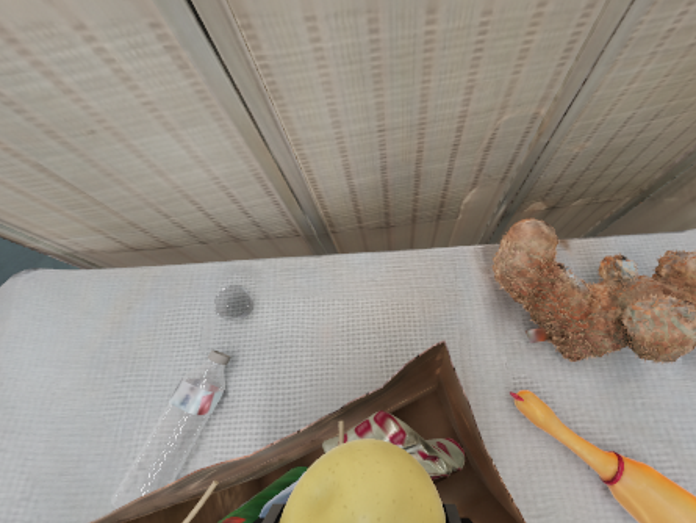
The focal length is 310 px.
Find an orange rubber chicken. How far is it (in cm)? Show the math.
Position in the image: (656, 494)
Endpoints: (621, 505), (650, 466)
Apparent span = √((650 - 621)² + (505 - 466)²) = 49 px
Real span ≈ 6.1 cm
Distance = focal length · real span / apparent span = 310 · 6.1 / 49 = 38.6 cm
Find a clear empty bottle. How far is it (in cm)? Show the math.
Position in the image: (175, 428)
Endpoints: (153, 426), (190, 448)
Apparent span = √((190 - 153)² + (448 - 426)²) = 43 px
Real span ≈ 5.7 cm
Distance = focal length · real span / apparent span = 310 · 5.7 / 43 = 41.1 cm
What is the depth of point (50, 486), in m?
0.437
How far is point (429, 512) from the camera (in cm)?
12.1
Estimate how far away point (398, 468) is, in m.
0.130
